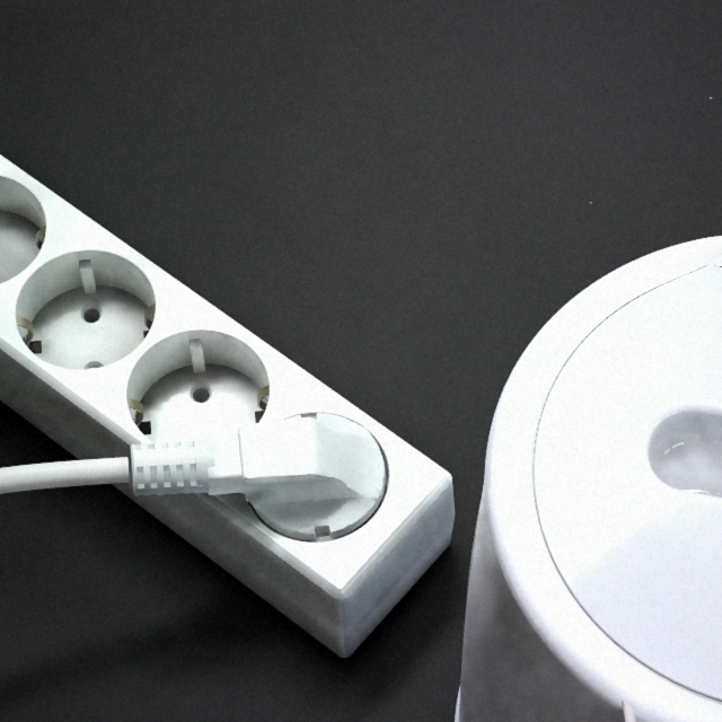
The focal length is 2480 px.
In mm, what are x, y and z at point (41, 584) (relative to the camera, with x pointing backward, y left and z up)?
(-692, 89, -63)

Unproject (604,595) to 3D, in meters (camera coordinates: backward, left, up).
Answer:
(-0.490, -0.048, -0.046)

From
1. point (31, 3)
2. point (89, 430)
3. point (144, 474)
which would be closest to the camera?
point (144, 474)

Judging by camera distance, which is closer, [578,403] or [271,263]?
[578,403]

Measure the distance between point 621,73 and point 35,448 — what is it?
0.22 metres

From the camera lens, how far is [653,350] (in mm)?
517

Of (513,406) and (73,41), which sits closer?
(513,406)

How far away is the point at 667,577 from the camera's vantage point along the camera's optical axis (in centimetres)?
48.9

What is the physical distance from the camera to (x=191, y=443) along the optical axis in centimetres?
65.1

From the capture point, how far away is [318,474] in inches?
25.30

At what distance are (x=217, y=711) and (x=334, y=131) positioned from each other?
0.20 m

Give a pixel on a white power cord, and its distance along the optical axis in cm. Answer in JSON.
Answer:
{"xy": [65, 477], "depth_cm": 64.1}

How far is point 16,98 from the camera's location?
779mm

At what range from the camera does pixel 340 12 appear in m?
0.79

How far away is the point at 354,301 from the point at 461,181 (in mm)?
54

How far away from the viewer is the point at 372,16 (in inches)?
31.20

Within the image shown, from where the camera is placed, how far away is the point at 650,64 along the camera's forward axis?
0.78 meters

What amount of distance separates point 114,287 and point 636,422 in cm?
24.7
